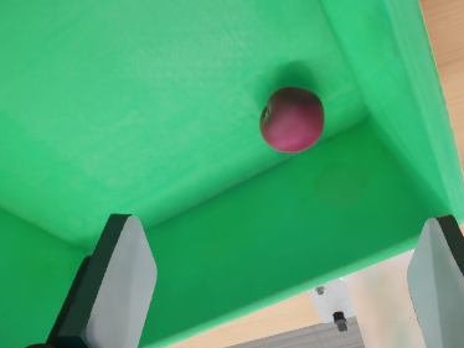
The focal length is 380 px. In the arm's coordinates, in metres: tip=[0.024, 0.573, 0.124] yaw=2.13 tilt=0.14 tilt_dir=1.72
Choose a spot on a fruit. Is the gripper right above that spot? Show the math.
Fruit: pixel (283, 126)
Spot straight below the gripper: (246, 13)
Error right in the picture ≈ 0.021 m
Error up in the picture ≈ -0.068 m
Picture right, in the arm's axes = (cos(yaw), sin(yaw)) = (cos(2.13), sin(2.13)) = (-0.531, 0.848)
Picture up, in the arm's axes = (-sin(yaw), cos(yaw)) = (-0.848, -0.531)
Move = error right × picture right + error up × picture up = 0.021 × (-0.531, 0.848) + (-0.068) × (-0.848, -0.531) = (0.047, 0.054) m
New position = tip + move = (0.024, 0.573) + (0.047, 0.054) = (0.071, 0.627) m
Distance to move = √(0.047² + 0.054²) = 0.072 m
Lined up (within 0.02 m)? 0.072 ≥ 0.02, so no
